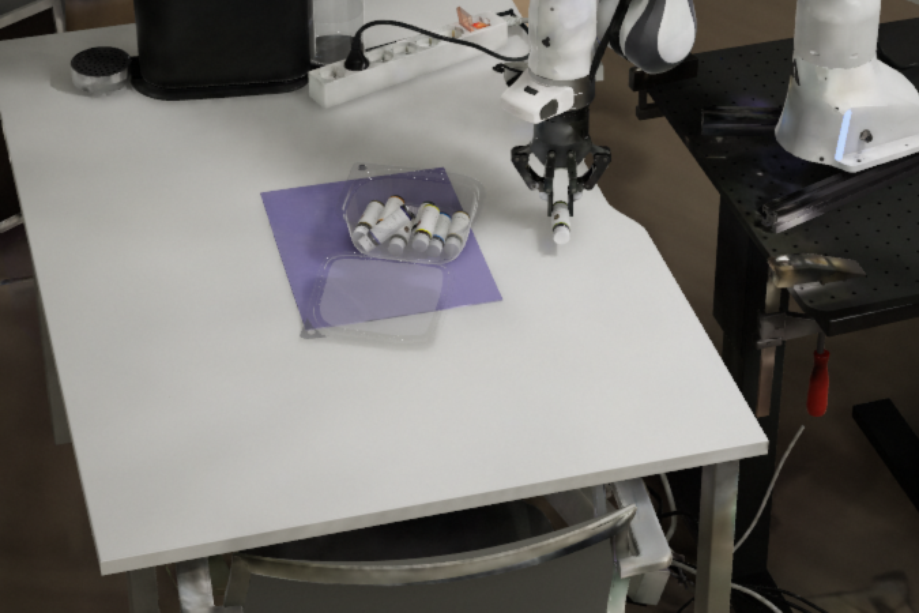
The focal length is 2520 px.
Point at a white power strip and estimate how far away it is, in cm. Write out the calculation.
Position in the image: (424, 60)
Endpoints: (387, 45), (399, 83)
Span in pixels = √((399 − 387)² + (83 − 45)²) = 40 px
True span ≈ 5.9 cm
Depth = focal length × true span / span in pixels = 2520 × 5.9 / 40 = 371.7 cm
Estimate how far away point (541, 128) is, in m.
3.30
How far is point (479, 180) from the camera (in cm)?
350.0
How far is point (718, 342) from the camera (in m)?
4.43
